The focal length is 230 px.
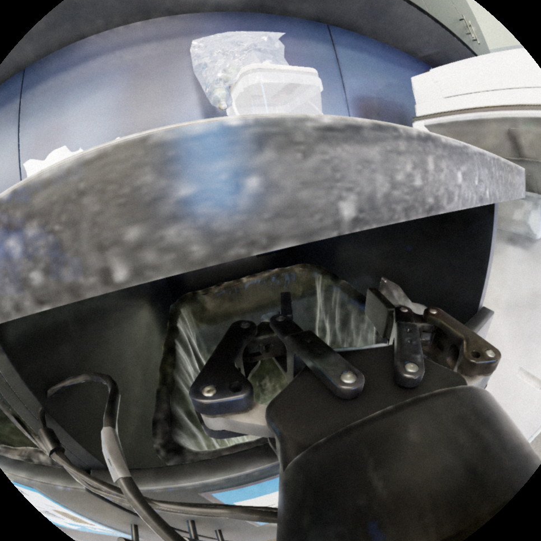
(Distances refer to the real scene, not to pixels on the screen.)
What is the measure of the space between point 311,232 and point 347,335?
0.409m

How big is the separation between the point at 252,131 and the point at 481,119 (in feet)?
1.095

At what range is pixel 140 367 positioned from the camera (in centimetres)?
26.3

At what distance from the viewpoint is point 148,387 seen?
0.862ft

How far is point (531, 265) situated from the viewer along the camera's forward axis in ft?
0.956

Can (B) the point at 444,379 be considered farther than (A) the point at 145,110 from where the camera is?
No

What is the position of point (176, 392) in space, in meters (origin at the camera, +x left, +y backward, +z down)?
(0.118, -0.248, 0.154)

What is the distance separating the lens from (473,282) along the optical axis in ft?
0.697

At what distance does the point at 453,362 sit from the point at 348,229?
0.106 meters

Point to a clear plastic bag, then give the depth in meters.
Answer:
(225, 58), 0.375 meters

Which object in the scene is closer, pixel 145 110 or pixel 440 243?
pixel 440 243

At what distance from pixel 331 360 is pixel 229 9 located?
968 mm

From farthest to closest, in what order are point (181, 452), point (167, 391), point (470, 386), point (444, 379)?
point (167, 391) → point (181, 452) → point (444, 379) → point (470, 386)

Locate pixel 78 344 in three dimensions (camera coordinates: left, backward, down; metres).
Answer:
(0.162, -0.142, 0.063)

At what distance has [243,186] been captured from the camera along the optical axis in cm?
4.9

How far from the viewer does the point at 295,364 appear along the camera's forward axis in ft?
0.329

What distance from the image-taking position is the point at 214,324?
51.3 cm

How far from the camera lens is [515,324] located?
1.131ft
